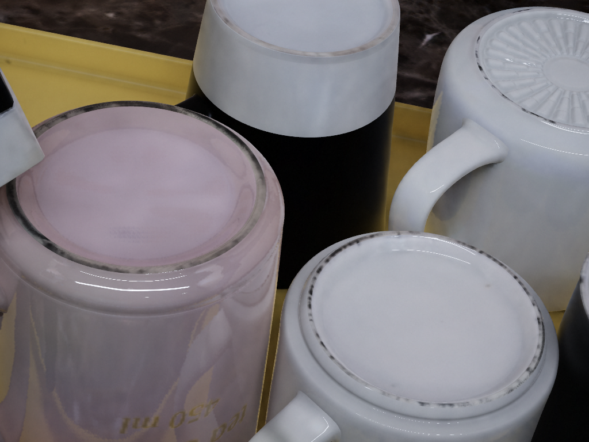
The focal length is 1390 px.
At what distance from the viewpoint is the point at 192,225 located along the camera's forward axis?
0.385 metres

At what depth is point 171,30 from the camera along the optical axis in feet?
2.123

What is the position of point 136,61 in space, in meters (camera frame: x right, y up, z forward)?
(-0.069, 0.069, 0.603)

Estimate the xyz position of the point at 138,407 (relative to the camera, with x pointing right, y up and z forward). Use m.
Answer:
(-0.044, -0.053, 0.390)

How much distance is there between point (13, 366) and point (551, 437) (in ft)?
0.536

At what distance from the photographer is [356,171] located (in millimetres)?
504

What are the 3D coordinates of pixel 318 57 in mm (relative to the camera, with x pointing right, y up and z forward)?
(8, 55, 466)

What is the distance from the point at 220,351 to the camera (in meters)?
0.388

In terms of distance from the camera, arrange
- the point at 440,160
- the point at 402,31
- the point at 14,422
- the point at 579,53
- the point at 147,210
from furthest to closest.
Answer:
the point at 402,31
the point at 579,53
the point at 440,160
the point at 14,422
the point at 147,210

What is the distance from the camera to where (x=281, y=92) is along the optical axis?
47.4cm

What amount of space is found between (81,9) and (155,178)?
0.273m

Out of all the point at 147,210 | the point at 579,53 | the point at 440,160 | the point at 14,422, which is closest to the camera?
the point at 147,210

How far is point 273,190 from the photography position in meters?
0.396

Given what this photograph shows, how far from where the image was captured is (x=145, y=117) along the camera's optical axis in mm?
413

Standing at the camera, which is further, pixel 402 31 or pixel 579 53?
pixel 402 31

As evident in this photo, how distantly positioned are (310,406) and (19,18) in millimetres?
313

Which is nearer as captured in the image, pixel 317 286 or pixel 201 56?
pixel 317 286

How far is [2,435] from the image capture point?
42.9cm

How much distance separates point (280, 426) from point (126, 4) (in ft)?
1.043

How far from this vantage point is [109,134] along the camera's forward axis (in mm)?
408

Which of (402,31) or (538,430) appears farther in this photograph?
(402,31)

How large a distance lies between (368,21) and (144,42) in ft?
0.577

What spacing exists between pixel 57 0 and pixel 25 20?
2.2 cm
